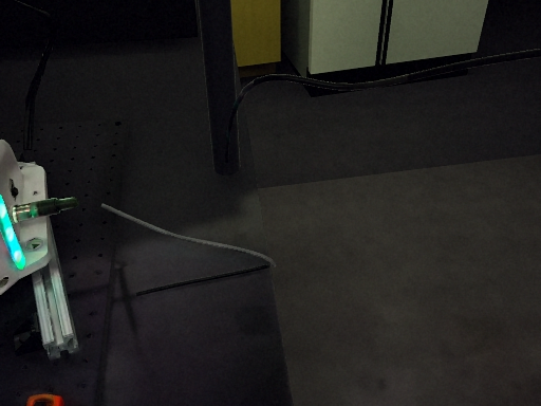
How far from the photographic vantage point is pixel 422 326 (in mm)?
1527

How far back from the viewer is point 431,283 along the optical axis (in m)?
1.641

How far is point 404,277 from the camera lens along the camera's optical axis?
1661mm

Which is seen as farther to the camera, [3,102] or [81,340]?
[3,102]

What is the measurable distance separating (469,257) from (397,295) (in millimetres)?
280

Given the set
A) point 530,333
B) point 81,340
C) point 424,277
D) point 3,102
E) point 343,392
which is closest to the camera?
point 81,340

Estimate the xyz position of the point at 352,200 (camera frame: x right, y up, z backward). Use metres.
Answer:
(0.275, 0.009, -1.932)

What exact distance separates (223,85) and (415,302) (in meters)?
1.130

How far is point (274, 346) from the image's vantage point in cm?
52.0

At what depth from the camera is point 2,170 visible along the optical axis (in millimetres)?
525

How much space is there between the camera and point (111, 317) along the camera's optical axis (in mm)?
547

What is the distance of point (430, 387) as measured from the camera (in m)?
1.386

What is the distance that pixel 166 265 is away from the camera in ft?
1.962

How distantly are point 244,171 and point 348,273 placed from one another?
3.346ft

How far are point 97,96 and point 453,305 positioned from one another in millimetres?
1134

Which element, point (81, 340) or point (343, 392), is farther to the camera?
point (343, 392)

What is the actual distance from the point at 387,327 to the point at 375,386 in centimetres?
18.5

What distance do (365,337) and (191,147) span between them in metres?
0.921

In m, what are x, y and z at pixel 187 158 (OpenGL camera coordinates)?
(-0.107, 0.058, -0.745)

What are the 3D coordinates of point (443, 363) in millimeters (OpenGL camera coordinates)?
(432, -400, -1438)

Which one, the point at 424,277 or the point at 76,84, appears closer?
the point at 76,84

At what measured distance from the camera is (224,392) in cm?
48.5

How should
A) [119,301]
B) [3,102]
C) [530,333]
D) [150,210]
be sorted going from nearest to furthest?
[119,301] → [150,210] → [3,102] → [530,333]
